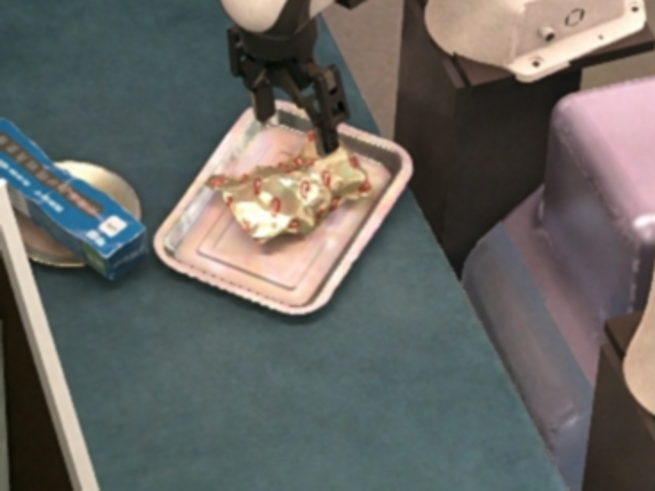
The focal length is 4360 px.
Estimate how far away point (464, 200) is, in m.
4.496
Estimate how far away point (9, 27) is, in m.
4.370
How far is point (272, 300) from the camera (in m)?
4.123
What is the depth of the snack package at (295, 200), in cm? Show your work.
Real span ≈ 7.7 cm
Edges: (278, 162), (310, 231)
Span in pixels = √((310 - 278)² + (231 - 162)²) = 76 px
Depth = focal length × real span / span in pixels = 4360 × 7.7 / 76 = 441.7 cm
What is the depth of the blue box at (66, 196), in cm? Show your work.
Real span ≈ 6.0 cm
Edges: (43, 228), (80, 178)
Span in pixels = √((80 - 43)² + (228 - 178)²) = 62 px
Depth = focal length × real span / span in pixels = 4360 × 6.0 / 62 = 421.9 cm
